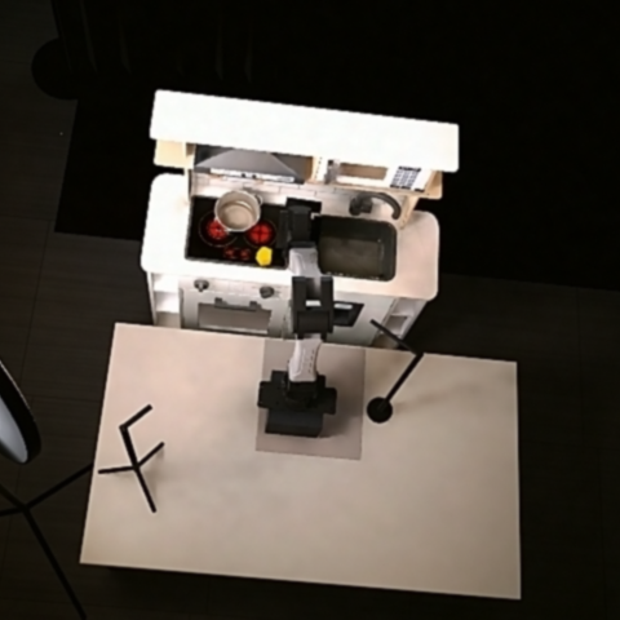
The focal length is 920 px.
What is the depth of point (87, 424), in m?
2.83
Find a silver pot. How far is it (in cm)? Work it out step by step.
Location: (243, 208)
Edge pixels: (232, 236), (241, 191)
Size in pixels = √((241 - 232)² + (236 - 191)²) = 46 px
True size ≈ 12.7 cm
Depth = focal length · true size / size in pixels = 920 · 12.7 / 46 = 254.0 cm
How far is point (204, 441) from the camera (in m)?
2.41
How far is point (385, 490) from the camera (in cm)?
241.0
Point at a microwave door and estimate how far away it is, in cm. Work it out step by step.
Location: (361, 172)
Edge pixels: (317, 170), (426, 182)
Size in pixels = √((426 - 317)² + (182 - 170)²) = 110 px
True size ≈ 26.6 cm
Depth = focal length · true size / size in pixels = 920 · 26.6 / 110 = 222.5 cm
